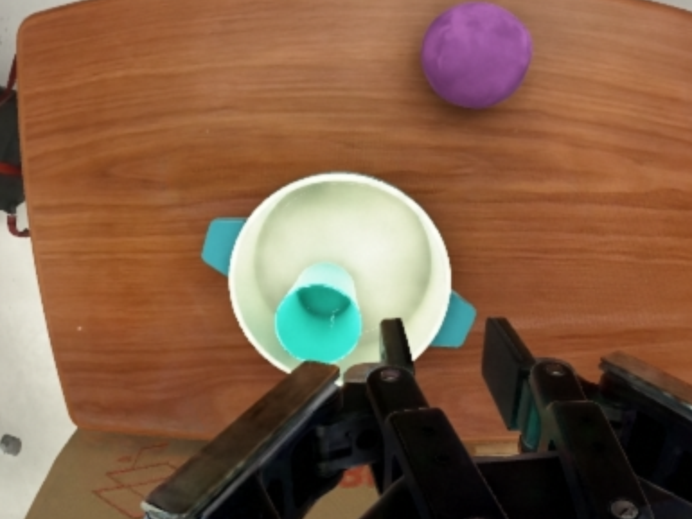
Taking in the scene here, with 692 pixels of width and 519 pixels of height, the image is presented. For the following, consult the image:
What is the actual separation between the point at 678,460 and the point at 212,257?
0.25 m

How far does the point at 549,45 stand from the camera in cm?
29.7

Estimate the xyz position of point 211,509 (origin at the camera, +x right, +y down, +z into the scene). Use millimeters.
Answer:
(-23, 41, 75)

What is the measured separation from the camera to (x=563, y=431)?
0.291ft

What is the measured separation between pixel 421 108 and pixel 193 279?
192 millimetres

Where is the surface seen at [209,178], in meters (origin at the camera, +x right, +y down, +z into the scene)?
(-0.090, -0.055, 0.327)

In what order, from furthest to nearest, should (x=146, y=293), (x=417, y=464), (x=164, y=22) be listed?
(x=146, y=293)
(x=164, y=22)
(x=417, y=464)

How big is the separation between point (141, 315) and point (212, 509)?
1.006 feet

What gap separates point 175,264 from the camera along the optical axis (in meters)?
0.34

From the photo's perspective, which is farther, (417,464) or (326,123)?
(326,123)

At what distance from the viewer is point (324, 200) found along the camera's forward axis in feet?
1.07

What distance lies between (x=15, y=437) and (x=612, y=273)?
1.64 metres

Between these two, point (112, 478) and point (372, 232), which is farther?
point (112, 478)

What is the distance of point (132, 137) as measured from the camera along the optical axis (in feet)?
1.05

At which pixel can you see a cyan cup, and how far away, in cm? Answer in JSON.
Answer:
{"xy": [329, 295], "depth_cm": 33.9}

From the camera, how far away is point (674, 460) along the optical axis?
0.318ft

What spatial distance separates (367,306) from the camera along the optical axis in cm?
34.3

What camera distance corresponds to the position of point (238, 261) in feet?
0.93
